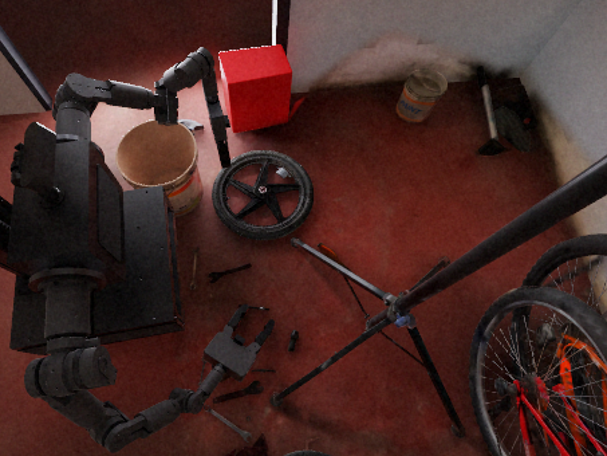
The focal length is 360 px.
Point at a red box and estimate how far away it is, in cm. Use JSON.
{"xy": [256, 71], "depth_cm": 163.3}
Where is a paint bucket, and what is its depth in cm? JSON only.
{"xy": [410, 103], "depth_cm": 183.4}
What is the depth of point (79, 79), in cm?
105.2
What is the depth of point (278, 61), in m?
1.66
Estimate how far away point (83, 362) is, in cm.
75.3
